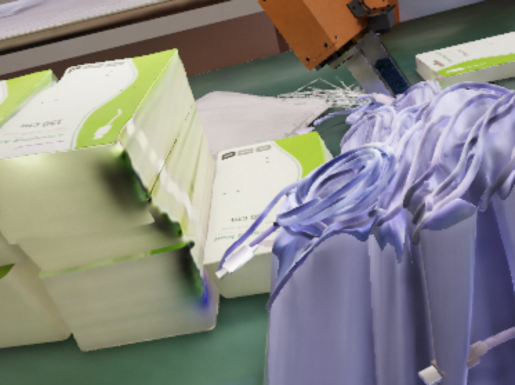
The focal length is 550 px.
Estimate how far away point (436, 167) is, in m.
0.298
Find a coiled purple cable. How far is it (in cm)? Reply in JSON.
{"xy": [363, 191], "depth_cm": 30.5}
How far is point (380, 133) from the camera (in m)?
0.466
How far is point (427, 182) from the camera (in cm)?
28.8
